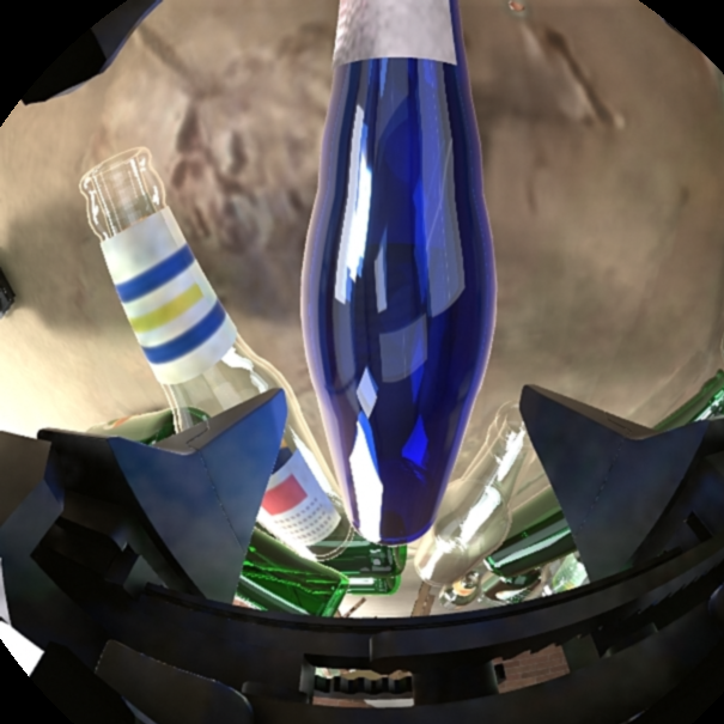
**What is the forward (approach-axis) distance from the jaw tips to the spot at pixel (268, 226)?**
28 millimetres

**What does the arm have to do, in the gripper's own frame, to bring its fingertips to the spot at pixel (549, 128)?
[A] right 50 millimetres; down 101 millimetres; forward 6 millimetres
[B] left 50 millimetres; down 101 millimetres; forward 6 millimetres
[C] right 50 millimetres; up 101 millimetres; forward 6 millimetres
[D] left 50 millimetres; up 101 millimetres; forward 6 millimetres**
C

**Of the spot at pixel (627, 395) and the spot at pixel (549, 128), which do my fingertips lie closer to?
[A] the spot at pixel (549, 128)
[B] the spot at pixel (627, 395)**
A

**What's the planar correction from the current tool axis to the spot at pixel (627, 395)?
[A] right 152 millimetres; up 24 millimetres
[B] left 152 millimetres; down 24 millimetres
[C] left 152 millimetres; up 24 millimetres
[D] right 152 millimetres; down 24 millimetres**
D

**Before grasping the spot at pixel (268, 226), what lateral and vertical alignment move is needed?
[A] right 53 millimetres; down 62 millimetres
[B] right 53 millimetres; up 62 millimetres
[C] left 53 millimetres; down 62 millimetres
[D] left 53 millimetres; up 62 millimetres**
D

